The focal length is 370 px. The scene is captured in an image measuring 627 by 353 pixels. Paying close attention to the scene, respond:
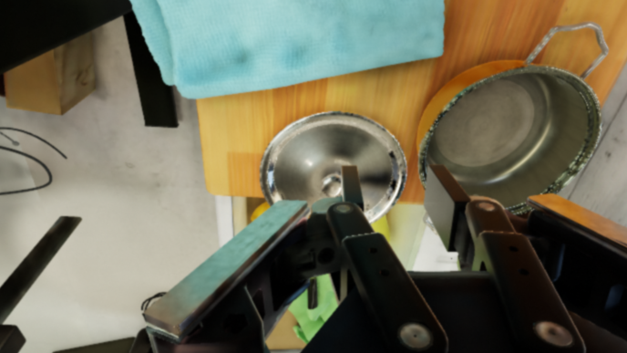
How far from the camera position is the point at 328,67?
0.628ft

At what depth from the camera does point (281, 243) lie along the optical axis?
0.359 feet

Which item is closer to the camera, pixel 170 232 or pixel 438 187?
pixel 438 187

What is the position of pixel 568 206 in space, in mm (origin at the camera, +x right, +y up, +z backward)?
(78, -9, -114)

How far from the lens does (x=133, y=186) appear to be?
956 mm

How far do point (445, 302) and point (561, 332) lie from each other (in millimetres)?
24

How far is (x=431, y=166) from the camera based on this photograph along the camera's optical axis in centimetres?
16.1

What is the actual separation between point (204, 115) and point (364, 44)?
0.10 meters

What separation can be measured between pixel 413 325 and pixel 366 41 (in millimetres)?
152

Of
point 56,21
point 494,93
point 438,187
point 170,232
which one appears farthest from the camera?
point 170,232

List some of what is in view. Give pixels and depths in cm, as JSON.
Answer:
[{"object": "pot", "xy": [512, 142], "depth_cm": 23.7}]

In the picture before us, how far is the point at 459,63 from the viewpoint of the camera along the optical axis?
21.0 cm

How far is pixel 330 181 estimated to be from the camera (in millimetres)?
239

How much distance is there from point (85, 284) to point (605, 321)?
1.35m

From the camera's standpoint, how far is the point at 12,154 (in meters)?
0.90

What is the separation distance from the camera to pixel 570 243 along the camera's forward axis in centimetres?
10.8

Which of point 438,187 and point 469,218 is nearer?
point 469,218

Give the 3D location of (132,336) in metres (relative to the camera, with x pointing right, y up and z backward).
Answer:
(-0.630, -0.555, -1.311)
